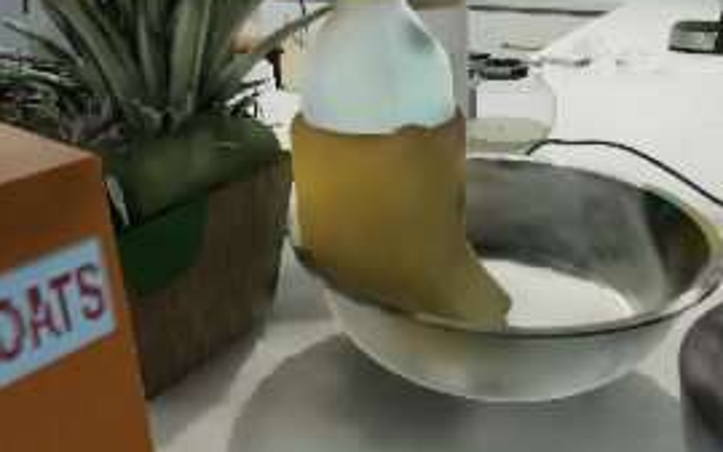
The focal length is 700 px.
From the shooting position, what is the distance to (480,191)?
0.57 metres

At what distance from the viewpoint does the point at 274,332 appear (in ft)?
1.74

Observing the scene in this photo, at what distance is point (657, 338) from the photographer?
1.266ft

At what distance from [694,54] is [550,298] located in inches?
44.27

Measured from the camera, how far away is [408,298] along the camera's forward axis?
40.6cm

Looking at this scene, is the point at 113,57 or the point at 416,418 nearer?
the point at 113,57

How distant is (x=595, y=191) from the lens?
1.756ft

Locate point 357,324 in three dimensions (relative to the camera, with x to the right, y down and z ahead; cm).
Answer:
(-0.3, 5.7, 40.1)

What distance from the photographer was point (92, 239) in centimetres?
26.0

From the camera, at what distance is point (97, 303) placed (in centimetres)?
26.8

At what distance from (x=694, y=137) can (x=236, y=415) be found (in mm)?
755

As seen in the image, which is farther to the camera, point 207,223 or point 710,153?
point 710,153

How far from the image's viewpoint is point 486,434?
42.5cm

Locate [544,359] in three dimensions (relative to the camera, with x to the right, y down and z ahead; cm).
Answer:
(9.2, 6.8, 35.8)

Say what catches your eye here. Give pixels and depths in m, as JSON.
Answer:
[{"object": "metal bowl", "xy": [560, 247], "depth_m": 0.551}, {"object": "green potted plant", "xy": [153, 44], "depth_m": 0.420}, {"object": "oil bottle", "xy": [389, 228], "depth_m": 0.384}]

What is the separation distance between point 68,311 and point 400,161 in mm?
180

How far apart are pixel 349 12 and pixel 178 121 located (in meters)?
0.13
